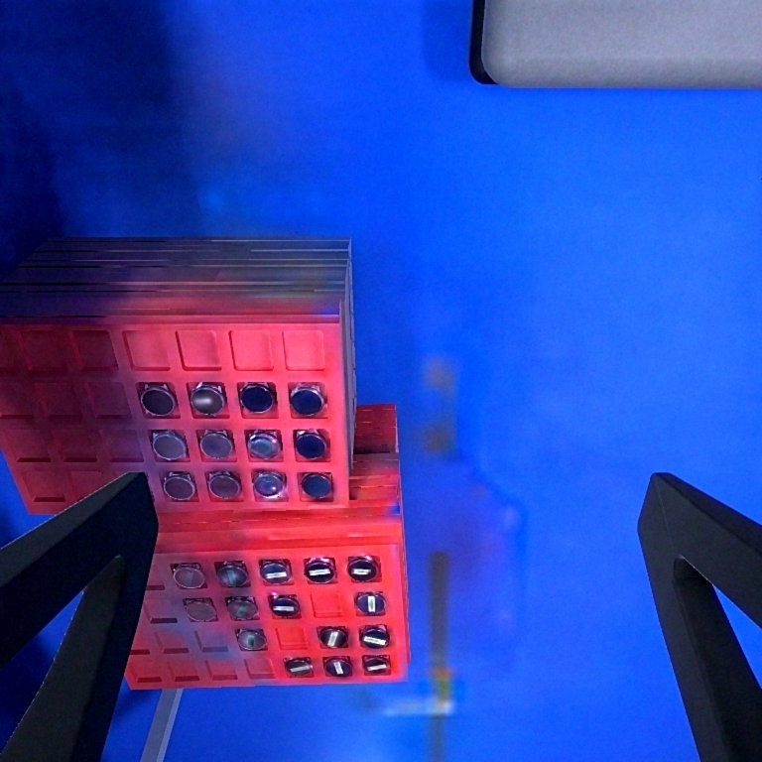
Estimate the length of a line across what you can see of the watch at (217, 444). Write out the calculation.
Physical span ≈ 4.7 cm
Edge pixels: (200, 444), (233, 444)
Apparent span = 233 - 200 = 33 px
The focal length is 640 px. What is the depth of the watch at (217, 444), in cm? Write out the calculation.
Distance = focal length · physical span / apparent span = 640 · 4.7 / 33 = 91.2 cm
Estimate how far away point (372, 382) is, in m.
1.21
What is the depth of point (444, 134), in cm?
96.5
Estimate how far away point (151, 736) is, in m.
1.51
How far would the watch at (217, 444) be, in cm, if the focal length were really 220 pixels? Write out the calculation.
Distance = focal length · physical span / apparent span = 220 · 4.7 / 33 = 31.3 cm
